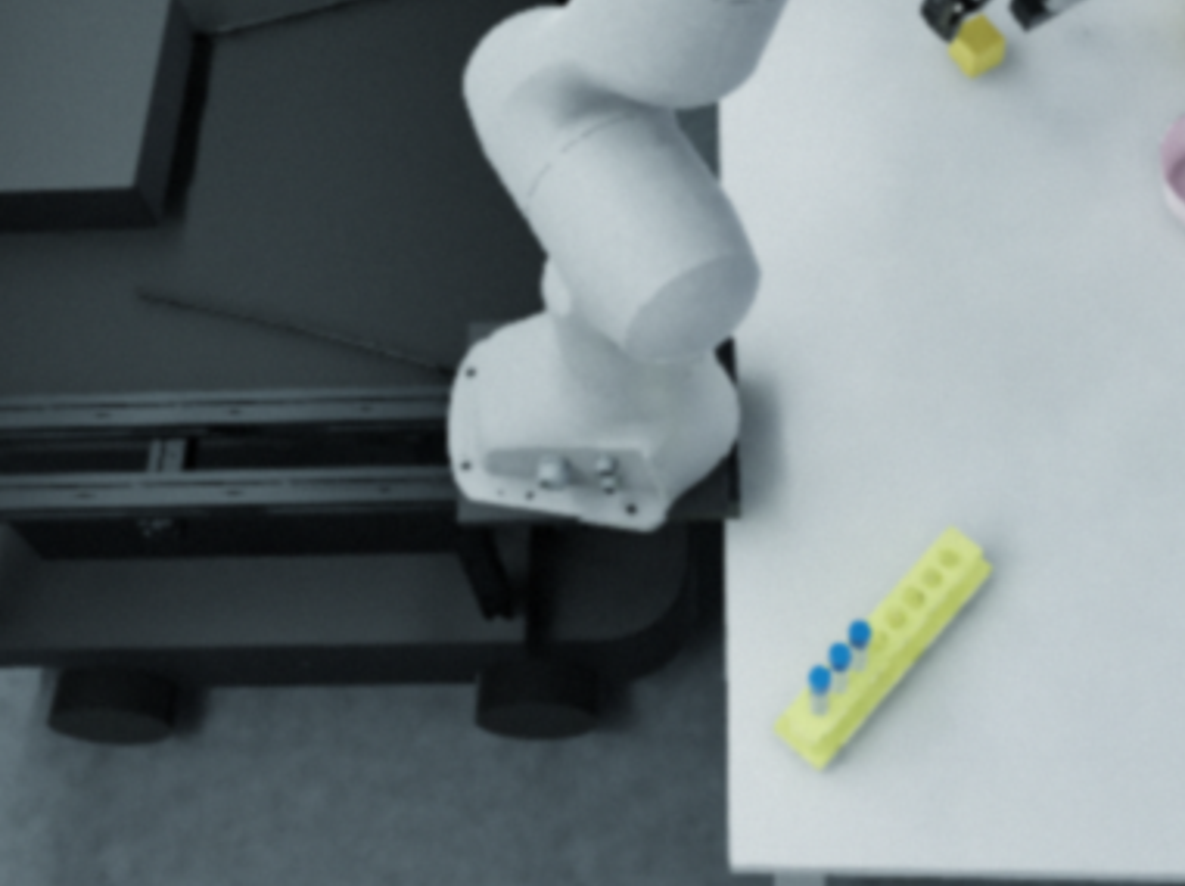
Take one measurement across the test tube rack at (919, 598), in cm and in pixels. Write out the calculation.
Real size ~ 19.6 cm
Edge pixels: (796, 748), (973, 543)
Size in pixels = sqrt((973 - 796)**2 + (748 - 543)**2) = 271 px
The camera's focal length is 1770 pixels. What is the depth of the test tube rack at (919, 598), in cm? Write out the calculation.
Distance = focal length * real size / size in pixels = 1770 * 19.6 / 271 = 128.0 cm
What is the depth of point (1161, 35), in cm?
160.0
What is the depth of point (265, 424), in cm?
145.1
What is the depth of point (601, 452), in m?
1.273
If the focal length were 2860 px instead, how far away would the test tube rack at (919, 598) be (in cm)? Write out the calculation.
Distance = focal length * real size / size in pixels = 2860 * 19.6 / 271 = 206.8 cm
